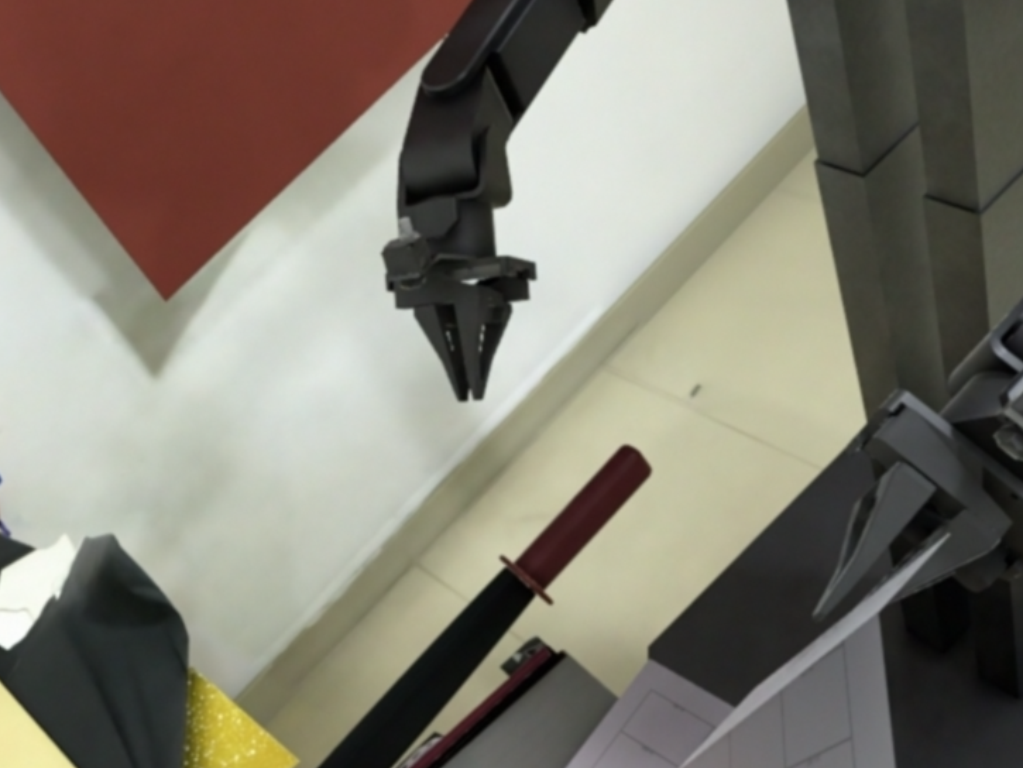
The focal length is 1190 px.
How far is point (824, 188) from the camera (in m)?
0.899
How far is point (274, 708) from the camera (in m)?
2.017
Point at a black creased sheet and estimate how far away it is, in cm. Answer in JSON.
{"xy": [122, 662], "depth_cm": 98.7}
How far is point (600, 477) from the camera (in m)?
0.919
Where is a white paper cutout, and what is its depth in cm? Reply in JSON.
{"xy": [13, 606], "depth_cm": 110.9}
